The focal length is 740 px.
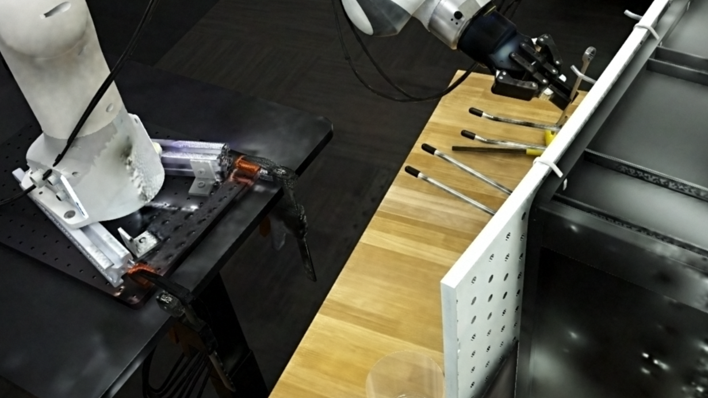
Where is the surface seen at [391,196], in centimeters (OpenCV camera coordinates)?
(5.8, -0.3, 112.7)

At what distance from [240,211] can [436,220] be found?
29.1 centimetres

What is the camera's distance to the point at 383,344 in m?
0.95

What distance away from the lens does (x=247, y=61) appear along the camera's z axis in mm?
2739

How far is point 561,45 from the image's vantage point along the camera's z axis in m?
2.58

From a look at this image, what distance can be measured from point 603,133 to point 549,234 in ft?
0.36

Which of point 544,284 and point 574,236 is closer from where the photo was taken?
point 574,236

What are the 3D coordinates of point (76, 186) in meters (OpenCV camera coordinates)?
(-0.374, -0.017, 0.992)

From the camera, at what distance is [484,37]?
1037 mm

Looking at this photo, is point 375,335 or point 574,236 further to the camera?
point 375,335

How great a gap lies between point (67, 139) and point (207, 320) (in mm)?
347

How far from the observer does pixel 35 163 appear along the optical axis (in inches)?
41.00

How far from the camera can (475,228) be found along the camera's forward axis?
106.4cm

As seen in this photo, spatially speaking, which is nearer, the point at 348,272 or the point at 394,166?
the point at 348,272

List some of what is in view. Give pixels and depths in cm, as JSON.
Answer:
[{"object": "double wire hook", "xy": [474, 111], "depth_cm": 72.8}]

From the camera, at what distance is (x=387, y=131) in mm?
2366

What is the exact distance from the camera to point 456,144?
1.19 meters

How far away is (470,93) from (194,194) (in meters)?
0.51
